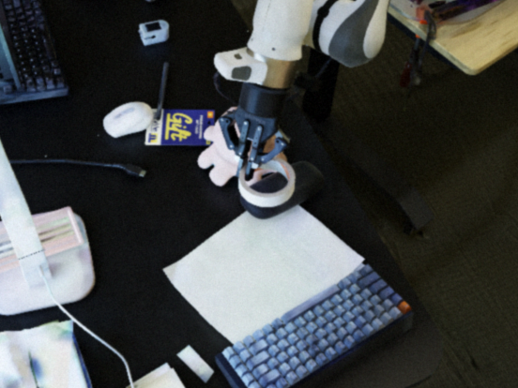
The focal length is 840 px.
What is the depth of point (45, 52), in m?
1.732
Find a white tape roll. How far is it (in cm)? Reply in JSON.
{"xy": [253, 196], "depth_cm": 137.4}
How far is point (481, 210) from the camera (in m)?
2.486
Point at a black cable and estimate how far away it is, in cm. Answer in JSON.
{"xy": [133, 171], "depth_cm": 157.0}
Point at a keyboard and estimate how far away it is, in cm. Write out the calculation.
Position in the image: (298, 348)
Endpoints: (296, 306), (337, 374)
Size in pixels = √((337 − 296)² + (374 − 306)²) = 79 px
True size ≈ 12.7 cm
Depth = focal length × true size / size in pixels = 840 × 12.7 / 79 = 135.0 cm
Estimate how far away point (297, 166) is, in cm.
156.6
